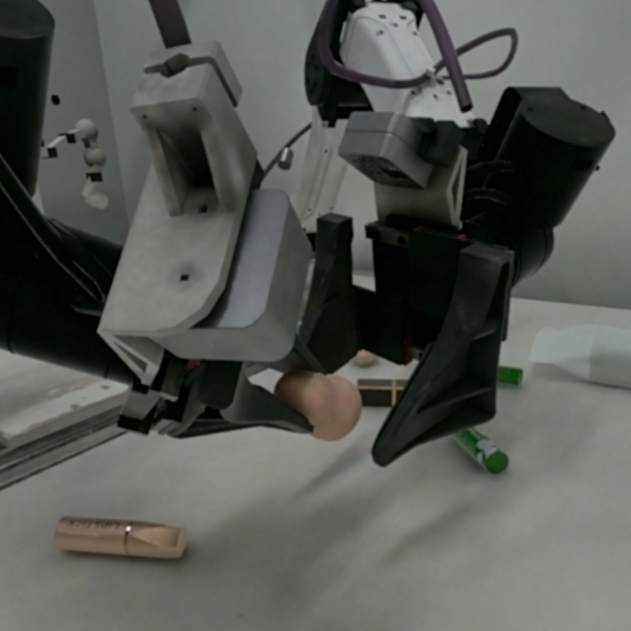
the beige makeup sponge at (325, 407)–the brown copper lipstick tube at (147, 544) distance: 14.0 cm.
farther from lens, the spot at pixel (223, 474) or the brown copper lipstick tube at (147, 544): The spot at pixel (223, 474).
the beige makeup sponge at (325, 407) camera distance: 28.2 cm.
the spot at pixel (257, 351) distance from viewpoint: 14.2 cm.
distance from the spot at pixel (300, 541) to the spot at pixel (616, 315): 68.3 cm.
spatial distance the spot at pixel (223, 474) to the spot at pixel (546, 565): 23.5 cm.
